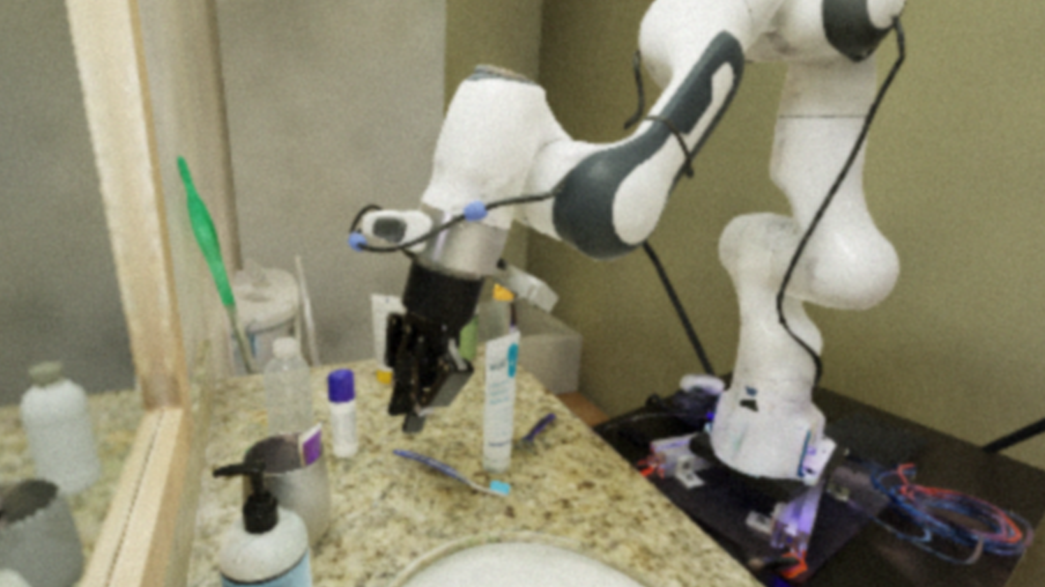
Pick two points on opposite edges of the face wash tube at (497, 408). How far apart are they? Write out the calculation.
Real size ≈ 16.8 cm
Opposite edges: (494, 459), (503, 337)
Size in pixels = √((503 − 494)² + (459 − 337)²) = 122 px
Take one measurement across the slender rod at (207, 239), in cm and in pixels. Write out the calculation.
Real size ≈ 38.5 cm
Opposite edges: (180, 157), (252, 373)
Size in pixels = √((252 − 180)² + (373 − 157)²) = 228 px
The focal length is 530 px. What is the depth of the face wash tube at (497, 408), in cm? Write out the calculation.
Depth = focal length × real size / size in pixels = 530 × 16.8 / 122 = 73.0 cm
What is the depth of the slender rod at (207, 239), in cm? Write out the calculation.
Depth = focal length × real size / size in pixels = 530 × 38.5 / 228 = 89.5 cm
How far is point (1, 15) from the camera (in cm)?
26.8
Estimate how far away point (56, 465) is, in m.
0.285
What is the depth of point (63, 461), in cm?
29.5
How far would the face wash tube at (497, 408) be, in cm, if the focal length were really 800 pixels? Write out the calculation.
Depth = focal length × real size / size in pixels = 800 × 16.8 / 122 = 110.2 cm
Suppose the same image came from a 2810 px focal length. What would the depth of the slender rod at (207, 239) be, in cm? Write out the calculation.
Depth = focal length × real size / size in pixels = 2810 × 38.5 / 228 = 474.5 cm
